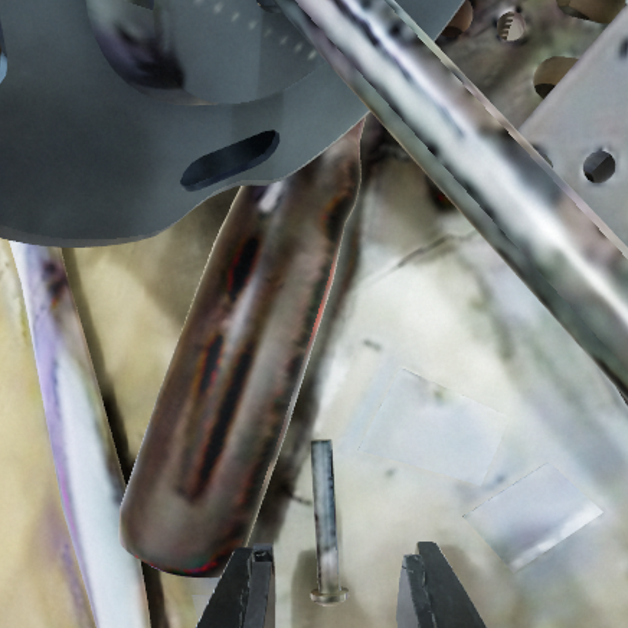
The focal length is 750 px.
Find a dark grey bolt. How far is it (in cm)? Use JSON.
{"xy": [323, 450], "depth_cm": 12.5}
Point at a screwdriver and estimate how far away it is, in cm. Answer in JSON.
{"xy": [268, 321], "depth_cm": 10.8}
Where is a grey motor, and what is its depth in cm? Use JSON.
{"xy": [78, 167], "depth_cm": 7.5}
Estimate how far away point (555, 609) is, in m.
0.127
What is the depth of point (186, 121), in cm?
8.0
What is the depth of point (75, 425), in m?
0.123
